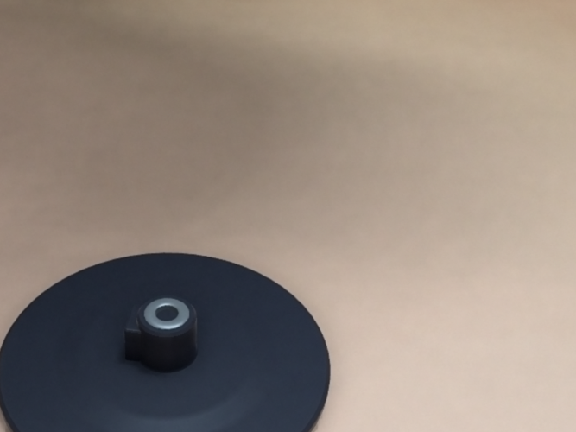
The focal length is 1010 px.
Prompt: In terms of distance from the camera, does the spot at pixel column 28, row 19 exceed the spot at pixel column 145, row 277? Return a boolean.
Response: true

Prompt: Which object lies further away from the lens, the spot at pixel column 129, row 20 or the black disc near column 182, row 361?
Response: the spot at pixel column 129, row 20

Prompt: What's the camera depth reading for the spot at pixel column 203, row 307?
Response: about 20.5 cm

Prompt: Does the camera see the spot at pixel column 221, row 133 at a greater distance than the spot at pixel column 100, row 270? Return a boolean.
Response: true

